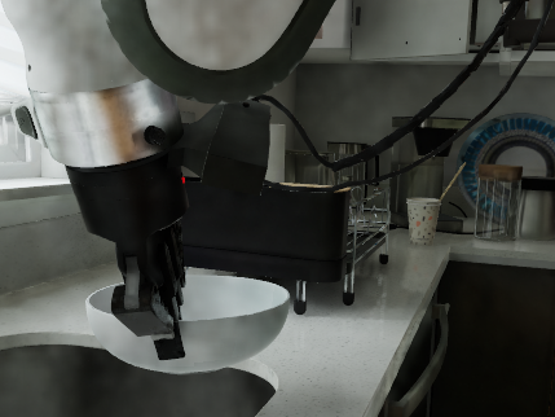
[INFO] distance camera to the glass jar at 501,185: 1.6 m
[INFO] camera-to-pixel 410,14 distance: 1.6 m
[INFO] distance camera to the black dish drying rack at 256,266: 0.9 m
